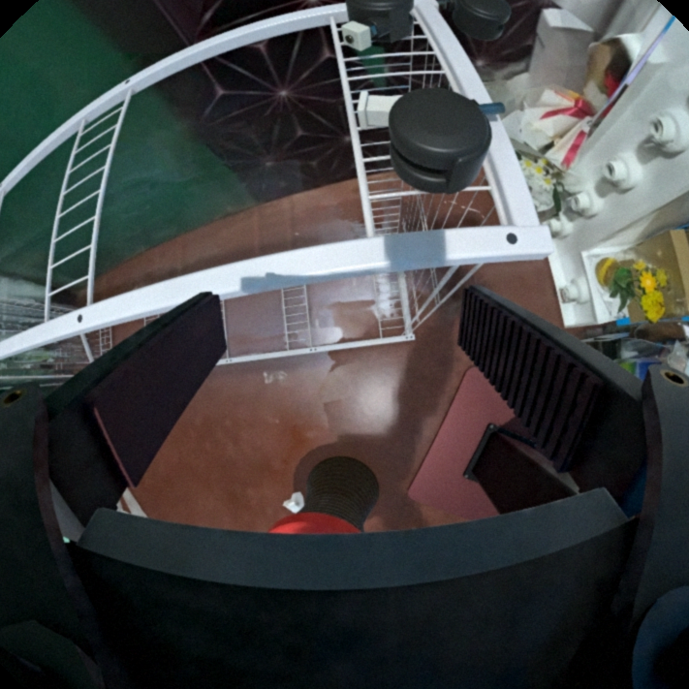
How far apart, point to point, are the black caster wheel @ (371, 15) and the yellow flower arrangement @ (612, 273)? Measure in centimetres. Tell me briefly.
Estimated: 84.9 cm.
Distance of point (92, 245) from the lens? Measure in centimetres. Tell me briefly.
Around 20.1 cm.
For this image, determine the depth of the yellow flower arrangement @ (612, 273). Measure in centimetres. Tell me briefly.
Roughly 63.4 cm.
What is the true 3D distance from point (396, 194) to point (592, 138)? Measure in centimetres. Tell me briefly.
75.6 cm or so.
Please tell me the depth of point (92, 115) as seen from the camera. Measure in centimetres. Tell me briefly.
About 22.5 cm from the camera.
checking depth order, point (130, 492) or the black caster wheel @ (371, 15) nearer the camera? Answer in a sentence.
It's the black caster wheel @ (371, 15).
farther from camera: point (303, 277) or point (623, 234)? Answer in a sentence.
Point (623, 234) sits farther back.
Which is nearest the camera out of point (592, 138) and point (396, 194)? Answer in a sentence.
Point (396, 194) sits closer.
